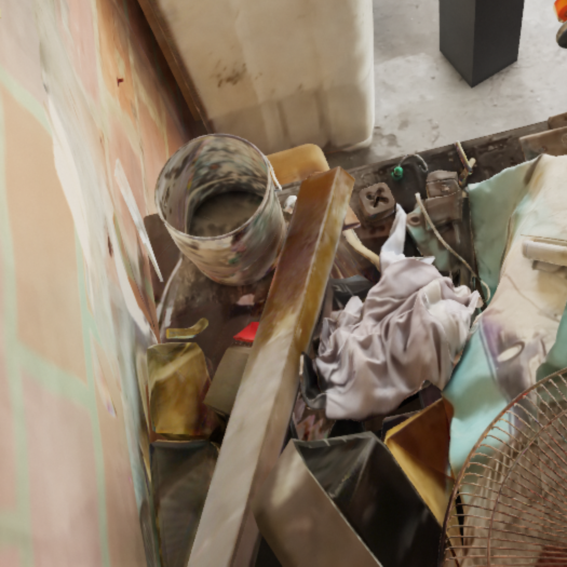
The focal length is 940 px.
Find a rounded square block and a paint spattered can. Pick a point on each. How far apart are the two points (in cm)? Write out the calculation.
Rounded square block: at (367, 199), depth ≈ 138.6 cm
Paint spattered can: at (205, 206), depth ≈ 141.8 cm
Offset in the image plane ≈ 24.3 cm
Depth offset = 141.8 - 138.6 = 3.2 cm
Straight-line distance = √(offset in the image plane² + depth offset²) = √(24.3² + 3.2²) = 24.5 cm
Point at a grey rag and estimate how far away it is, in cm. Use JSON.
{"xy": [382, 362], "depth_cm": 112.4}
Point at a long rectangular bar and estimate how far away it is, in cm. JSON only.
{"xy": [277, 394], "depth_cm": 112.6}
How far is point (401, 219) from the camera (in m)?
1.370
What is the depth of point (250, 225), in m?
1.235
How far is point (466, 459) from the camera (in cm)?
100.5
